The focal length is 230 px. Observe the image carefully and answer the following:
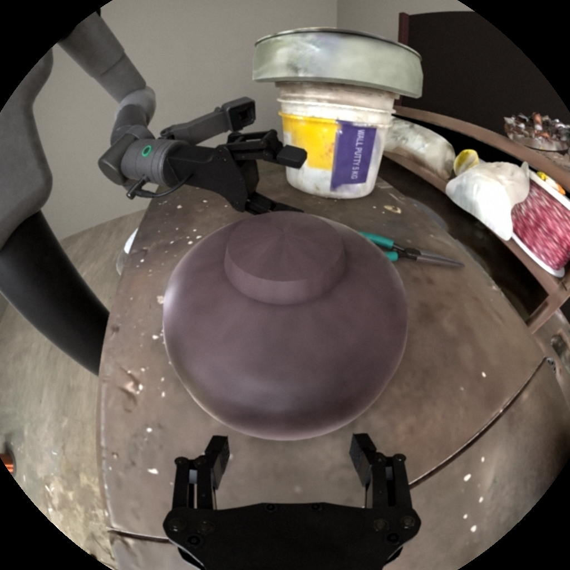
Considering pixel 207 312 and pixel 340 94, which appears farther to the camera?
pixel 340 94

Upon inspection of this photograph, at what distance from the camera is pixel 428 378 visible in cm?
15.8

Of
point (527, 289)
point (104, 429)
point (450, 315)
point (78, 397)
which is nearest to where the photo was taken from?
point (104, 429)

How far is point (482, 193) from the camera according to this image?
0.602 feet

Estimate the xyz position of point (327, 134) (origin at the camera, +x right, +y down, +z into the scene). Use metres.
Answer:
(0.061, -0.216, 0.278)

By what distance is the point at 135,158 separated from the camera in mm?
200

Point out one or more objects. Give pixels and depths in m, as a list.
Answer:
- green round cover (353,59): 0.159 m
- white plastic bag (478,178): 0.181 m
- white sack (441,161): 0.295 m
- purple rounded shell (239,343): 0.102 m
- needle nose pliers (436,259): 0.247 m

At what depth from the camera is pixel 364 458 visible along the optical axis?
0.088m

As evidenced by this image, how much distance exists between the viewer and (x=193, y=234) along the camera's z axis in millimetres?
294

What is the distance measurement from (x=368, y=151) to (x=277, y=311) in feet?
1.044

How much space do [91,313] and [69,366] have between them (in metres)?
1.260

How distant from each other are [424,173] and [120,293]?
510 millimetres

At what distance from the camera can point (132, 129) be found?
21.6cm

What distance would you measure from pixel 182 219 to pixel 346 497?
1.262 feet

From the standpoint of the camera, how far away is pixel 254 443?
0.433 feet

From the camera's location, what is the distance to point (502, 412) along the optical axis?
0.125m

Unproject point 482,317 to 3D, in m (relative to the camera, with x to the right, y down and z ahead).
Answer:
(0.230, 0.038, 0.195)

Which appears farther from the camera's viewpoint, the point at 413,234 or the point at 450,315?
the point at 413,234
